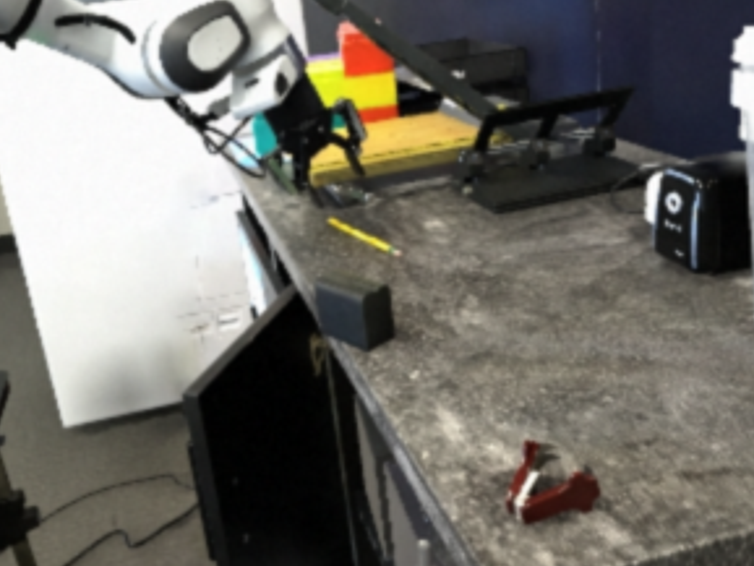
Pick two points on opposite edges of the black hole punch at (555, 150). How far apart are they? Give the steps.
True span ~ 23.3 cm
Edge pixels: (456, 169), (615, 140)
Span in pixels = sqrt((615 - 456)**2 + (169 - 140)**2) = 162 px
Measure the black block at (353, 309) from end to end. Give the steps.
True span ~ 7.5 cm
Edge pixels: (349, 271), (359, 349)
Span in pixels = sqrt((359 - 349)**2 + (349 - 271)**2) = 79 px
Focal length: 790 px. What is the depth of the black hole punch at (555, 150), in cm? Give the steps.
Distance = focal length * true span / span in pixels = 790 * 23.3 / 162 = 113.6 cm
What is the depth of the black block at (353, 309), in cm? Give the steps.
Distance = focal length * true span / span in pixels = 790 * 7.5 / 79 = 75.0 cm
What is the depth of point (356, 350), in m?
0.751
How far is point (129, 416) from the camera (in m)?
2.344
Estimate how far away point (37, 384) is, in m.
2.620
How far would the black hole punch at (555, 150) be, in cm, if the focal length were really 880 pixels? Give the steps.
Distance = focal length * true span / span in pixels = 880 * 23.3 / 162 = 126.6 cm
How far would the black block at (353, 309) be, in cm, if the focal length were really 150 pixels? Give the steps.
Distance = focal length * true span / span in pixels = 150 * 7.5 / 79 = 14.2 cm
